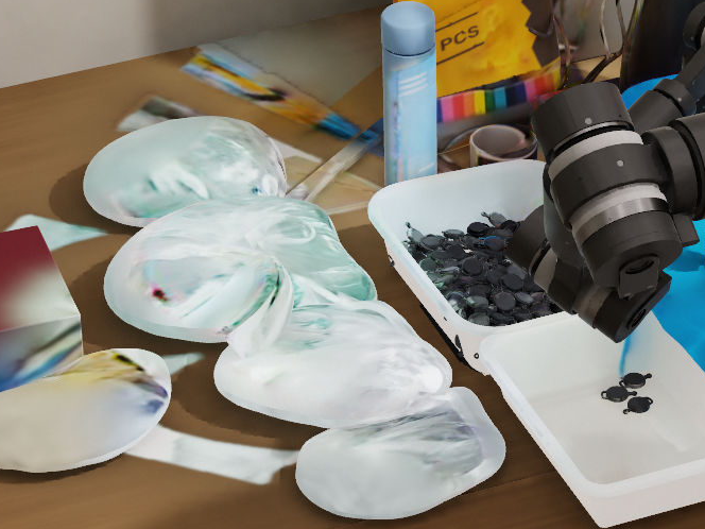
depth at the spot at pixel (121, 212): 4.64 m.
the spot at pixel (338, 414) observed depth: 4.27 m.
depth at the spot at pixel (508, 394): 4.24 m.
